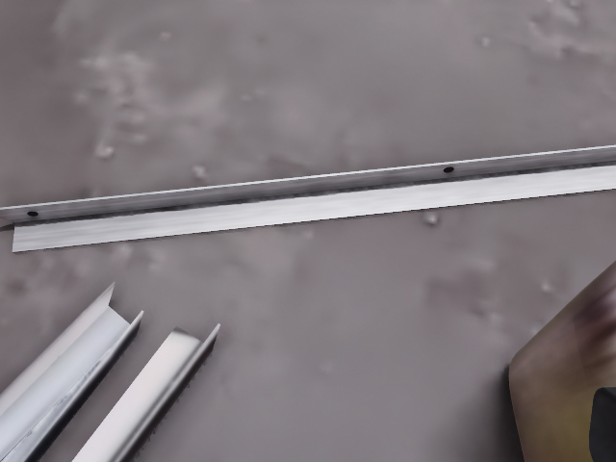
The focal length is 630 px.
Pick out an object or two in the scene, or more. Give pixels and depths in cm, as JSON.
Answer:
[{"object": "silver metal angle strip", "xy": [592, 177], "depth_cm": 36.5}]

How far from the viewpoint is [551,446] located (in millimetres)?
253

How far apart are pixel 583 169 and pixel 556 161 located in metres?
0.019

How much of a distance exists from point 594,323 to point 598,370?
0.60 inches

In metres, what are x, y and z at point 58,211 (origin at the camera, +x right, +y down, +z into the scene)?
(-0.138, -0.011, 0.354)

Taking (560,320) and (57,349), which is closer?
(560,320)

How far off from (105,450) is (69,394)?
3.5 centimetres

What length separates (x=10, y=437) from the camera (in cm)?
30.6

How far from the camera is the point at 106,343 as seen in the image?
1.067ft

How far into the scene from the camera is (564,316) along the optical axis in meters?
0.237

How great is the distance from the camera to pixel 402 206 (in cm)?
35.9

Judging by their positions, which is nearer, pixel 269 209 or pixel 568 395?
pixel 568 395

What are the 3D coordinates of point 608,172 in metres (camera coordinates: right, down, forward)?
(0.176, -0.034, 0.367)

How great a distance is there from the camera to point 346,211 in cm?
35.9

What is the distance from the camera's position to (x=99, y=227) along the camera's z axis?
0.357 m

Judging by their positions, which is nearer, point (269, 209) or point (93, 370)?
point (93, 370)

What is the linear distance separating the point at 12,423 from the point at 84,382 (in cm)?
3.7

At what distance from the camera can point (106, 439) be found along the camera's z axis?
0.307 metres
